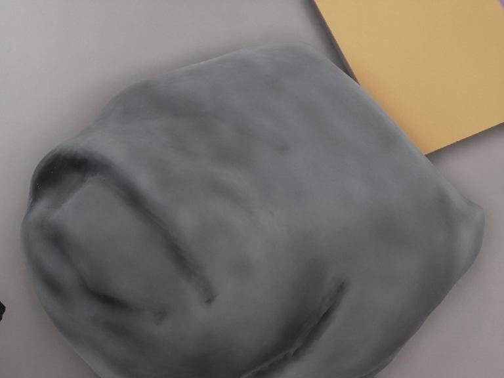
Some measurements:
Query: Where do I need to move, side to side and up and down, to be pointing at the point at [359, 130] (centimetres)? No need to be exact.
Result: 2 cm to the right, then 1 cm up.
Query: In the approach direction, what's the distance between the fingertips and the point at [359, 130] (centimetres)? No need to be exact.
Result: 3 cm.
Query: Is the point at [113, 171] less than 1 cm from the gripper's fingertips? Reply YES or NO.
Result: NO.
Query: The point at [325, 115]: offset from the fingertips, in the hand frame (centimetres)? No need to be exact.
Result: 1 cm to the right, then 2 cm up, then 3 cm forward.
